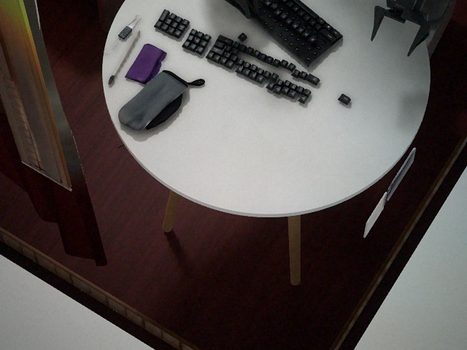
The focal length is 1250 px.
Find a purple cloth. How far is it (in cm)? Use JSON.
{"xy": [147, 61], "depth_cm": 305.0}
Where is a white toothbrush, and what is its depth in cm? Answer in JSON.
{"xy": [112, 78], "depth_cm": 302.8}
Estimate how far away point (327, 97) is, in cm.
302.1
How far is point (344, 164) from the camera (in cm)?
294.0
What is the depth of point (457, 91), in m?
3.894
